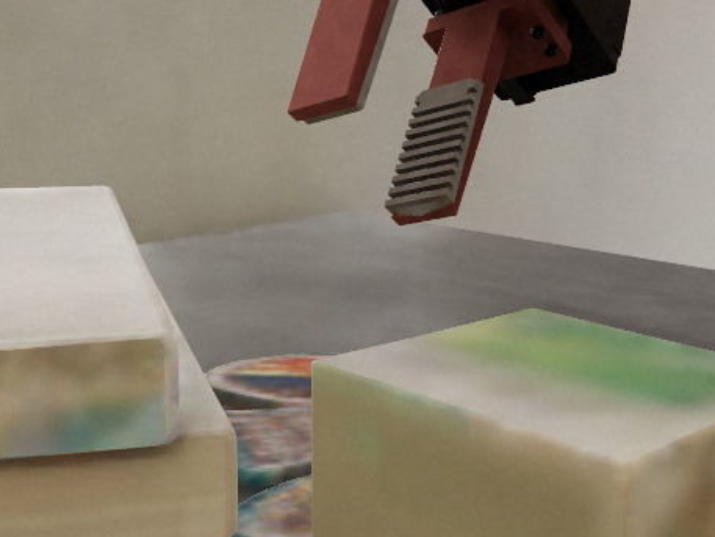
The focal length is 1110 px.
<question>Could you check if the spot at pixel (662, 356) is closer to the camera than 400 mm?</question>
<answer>yep</answer>
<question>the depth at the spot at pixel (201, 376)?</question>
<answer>around 301 mm</answer>
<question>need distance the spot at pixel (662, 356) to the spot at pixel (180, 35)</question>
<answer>around 553 mm</answer>
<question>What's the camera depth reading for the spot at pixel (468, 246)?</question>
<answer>around 744 mm</answer>
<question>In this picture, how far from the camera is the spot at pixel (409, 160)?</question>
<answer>around 302 mm</answer>
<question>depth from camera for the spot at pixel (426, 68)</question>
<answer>around 925 mm</answer>
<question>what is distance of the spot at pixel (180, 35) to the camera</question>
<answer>around 743 mm</answer>
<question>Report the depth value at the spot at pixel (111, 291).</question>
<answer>around 282 mm</answer>
